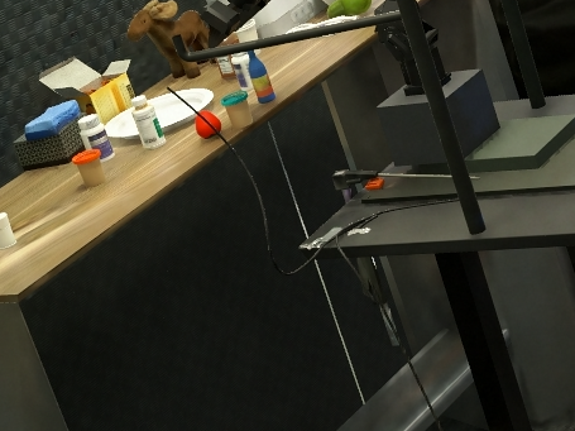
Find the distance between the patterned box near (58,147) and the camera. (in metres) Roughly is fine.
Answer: Measured from the camera, the patterned box near (58,147) is 4.1 metres away.
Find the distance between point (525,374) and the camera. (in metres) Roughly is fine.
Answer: Measured from the camera, point (525,374) is 4.9 metres away.
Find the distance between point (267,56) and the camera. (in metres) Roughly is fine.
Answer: Measured from the camera, point (267,56) is 4.4 metres away.
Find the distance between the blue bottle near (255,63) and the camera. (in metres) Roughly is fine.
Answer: Measured from the camera, the blue bottle near (255,63) is 4.1 metres away.
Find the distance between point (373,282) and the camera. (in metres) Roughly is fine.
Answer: Measured from the camera, point (373,282) is 4.0 metres away.
